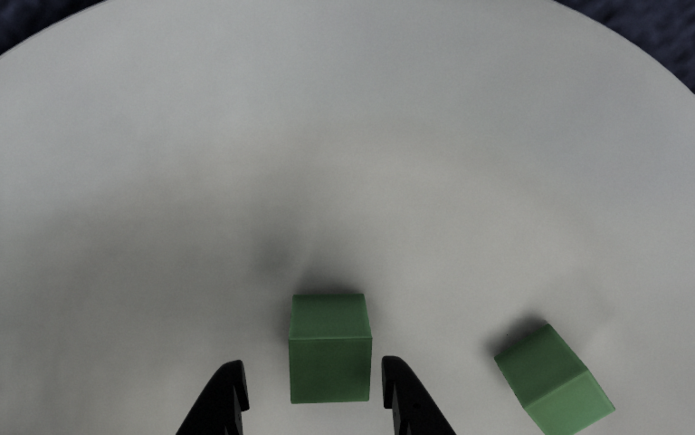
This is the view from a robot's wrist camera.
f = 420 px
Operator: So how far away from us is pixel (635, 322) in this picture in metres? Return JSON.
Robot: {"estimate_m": 0.127}
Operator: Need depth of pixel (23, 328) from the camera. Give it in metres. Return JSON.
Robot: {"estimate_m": 0.115}
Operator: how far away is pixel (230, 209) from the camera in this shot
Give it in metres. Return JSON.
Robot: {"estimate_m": 0.108}
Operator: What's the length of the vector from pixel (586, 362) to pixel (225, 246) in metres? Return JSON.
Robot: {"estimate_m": 0.119}
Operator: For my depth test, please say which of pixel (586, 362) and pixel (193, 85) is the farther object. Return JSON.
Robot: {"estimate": "pixel (586, 362)"}
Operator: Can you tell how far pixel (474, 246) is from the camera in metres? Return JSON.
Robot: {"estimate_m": 0.117}
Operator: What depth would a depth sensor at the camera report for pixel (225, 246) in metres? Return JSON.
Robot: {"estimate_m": 0.112}
